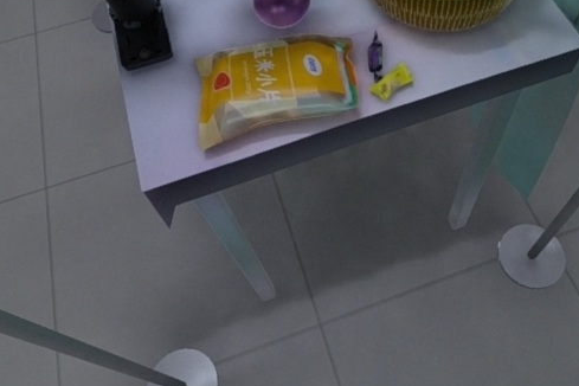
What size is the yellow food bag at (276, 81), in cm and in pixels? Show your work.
Real size ≈ 19.9 cm
Edge pixels: (201, 103), (350, 61)
Apparent size = √((350 - 201)² + (103 - 61)²) = 155 px
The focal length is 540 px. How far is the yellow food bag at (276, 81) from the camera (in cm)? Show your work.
Depth = focal length × real size / apparent size = 540 × 19.9 / 155 = 69.3 cm
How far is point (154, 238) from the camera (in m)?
1.400
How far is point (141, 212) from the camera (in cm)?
144.0
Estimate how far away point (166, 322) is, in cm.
128.9
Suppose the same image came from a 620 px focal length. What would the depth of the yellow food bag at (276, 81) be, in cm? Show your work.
Depth = focal length × real size / apparent size = 620 × 19.9 / 155 = 79.6 cm
